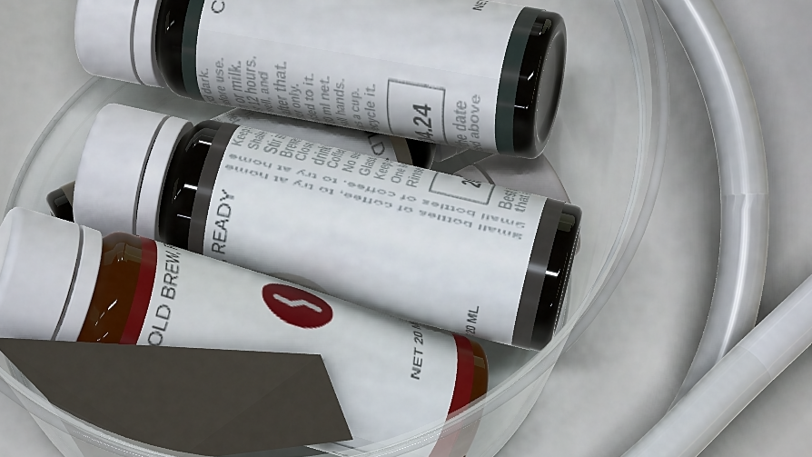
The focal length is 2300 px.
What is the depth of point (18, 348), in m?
0.340
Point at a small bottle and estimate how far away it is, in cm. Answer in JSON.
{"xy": [341, 215], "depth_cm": 35.3}
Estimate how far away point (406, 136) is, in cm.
37.1
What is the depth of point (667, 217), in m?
0.405
